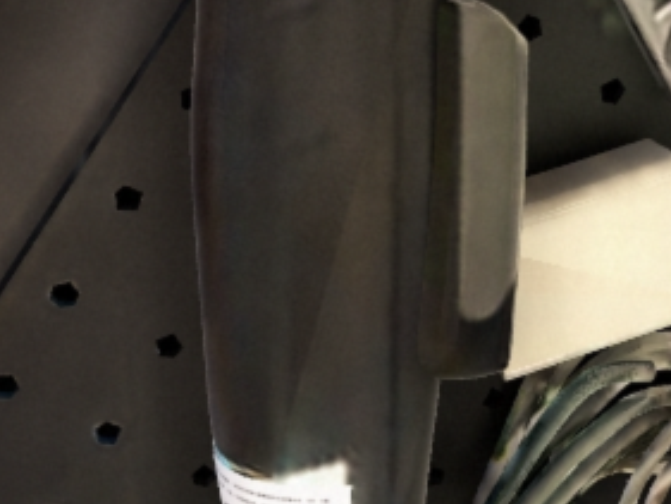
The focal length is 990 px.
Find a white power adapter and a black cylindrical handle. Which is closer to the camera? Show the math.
White power adapter: at (633, 261), depth ≈ 20.9 cm
Black cylindrical handle: at (330, 41), depth ≈ 15.5 cm
Comparison: 15.5 < 20.9
Closer: black cylindrical handle
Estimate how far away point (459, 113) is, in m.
0.162
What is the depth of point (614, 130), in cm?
22.3
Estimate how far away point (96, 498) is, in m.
0.228
